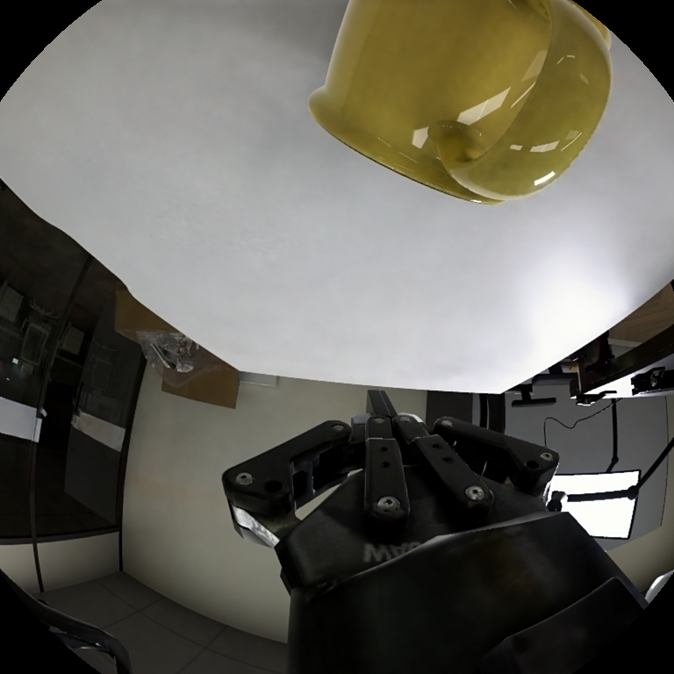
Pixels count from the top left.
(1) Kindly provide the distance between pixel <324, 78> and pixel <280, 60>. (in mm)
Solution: 27 millimetres
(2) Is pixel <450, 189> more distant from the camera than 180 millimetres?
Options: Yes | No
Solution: No
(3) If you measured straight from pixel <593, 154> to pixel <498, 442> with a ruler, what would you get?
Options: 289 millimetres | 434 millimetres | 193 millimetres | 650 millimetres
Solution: 193 millimetres
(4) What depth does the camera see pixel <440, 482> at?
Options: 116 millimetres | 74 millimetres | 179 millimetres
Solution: 74 millimetres
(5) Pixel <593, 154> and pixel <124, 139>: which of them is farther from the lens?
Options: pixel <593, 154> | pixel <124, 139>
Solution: pixel <124, 139>
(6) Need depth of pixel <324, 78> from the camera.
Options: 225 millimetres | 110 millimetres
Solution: 110 millimetres
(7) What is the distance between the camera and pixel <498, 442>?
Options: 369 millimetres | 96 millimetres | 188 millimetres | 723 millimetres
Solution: 96 millimetres
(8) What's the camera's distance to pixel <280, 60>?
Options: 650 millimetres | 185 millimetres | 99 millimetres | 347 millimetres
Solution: 99 millimetres
